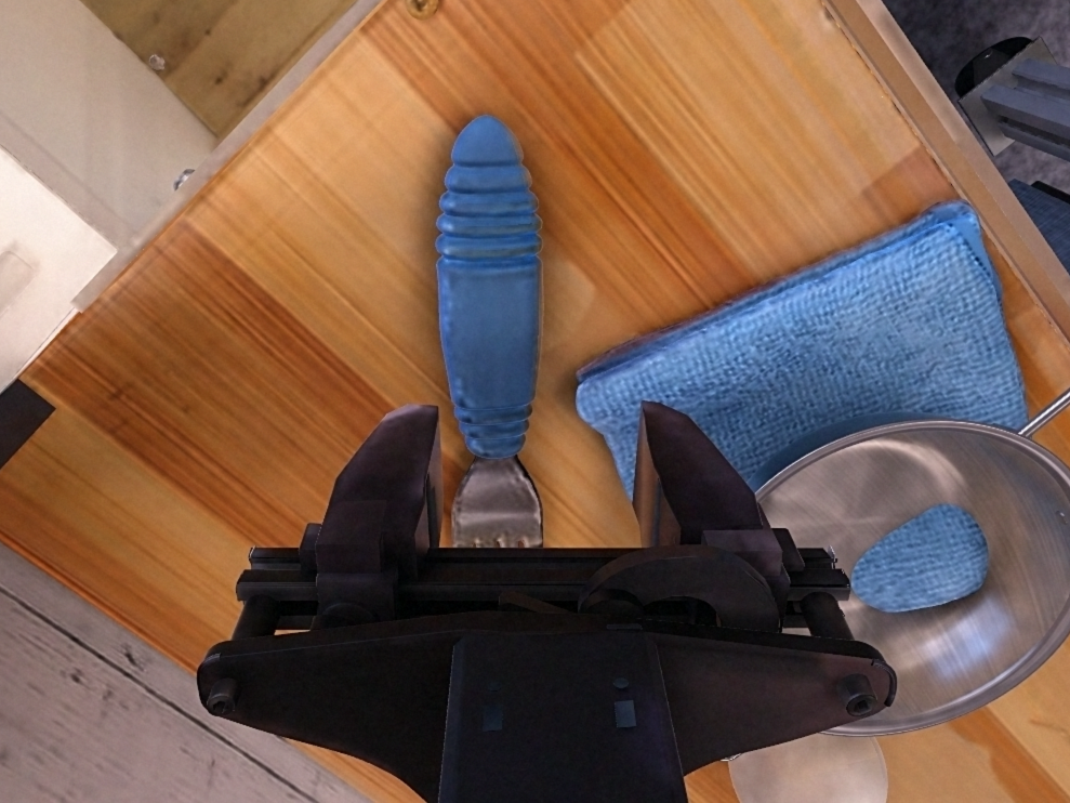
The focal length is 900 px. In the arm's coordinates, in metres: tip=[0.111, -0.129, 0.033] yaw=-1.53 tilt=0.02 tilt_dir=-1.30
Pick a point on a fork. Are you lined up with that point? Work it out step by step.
Fork: at (472, 336)
Where the gripper would land: (533, 378)
Gap right in the image ≈ -0.014 m
Gap up in the image ≈ 0.013 m
Image right, in the arm's axes = (cos(yaw), sin(yaw)) = (cos(-1.53), sin(-1.53)) = (0.041, -0.999)
Image up, in the arm's axes = (-sin(yaw), cos(yaw)) = (0.999, 0.041)
Move = gap right · image right + gap up · image up = -0.014 · (0.041, -0.999) + 0.013 · (0.999, 0.041) = (0.012, 0.015) m
New position = tip + move = (0.111, -0.129) + (0.012, 0.015) = (0.123, -0.114) m
Length of the move = √(0.012² + 0.015²) = 0.019 m
Lined up (within 0.02 m)? 0.019 < 0.02, so yes
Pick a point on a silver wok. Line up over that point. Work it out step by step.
Silver wok: at (1032, 551)
Where the gripper would land: (533, 378)
Gap right in the image ≈ 0.132 m
Gap up in the image ≈ -0.048 m
Image right, in the arm's axes = (cos(yaw), sin(yaw)) = (cos(-1.53), sin(-1.53)) = (0.041, -0.999)
Image up, in the arm's axes = (-sin(yaw), cos(yaw)) = (0.999, 0.041)
Move = gap right · image right + gap up · image up = 0.132 · (0.041, -0.999) + (-0.048) · (0.999, 0.041) = (-0.043, -0.134) m
New position = tip + move = (0.111, -0.129) + (-0.043, -0.134) = (0.068, -0.263) m
Length of the move = √((-0.043)² + (-0.134)²) = 0.141 m
Already lined up (within 0.02 m)? 0.141 ≥ 0.02, so no
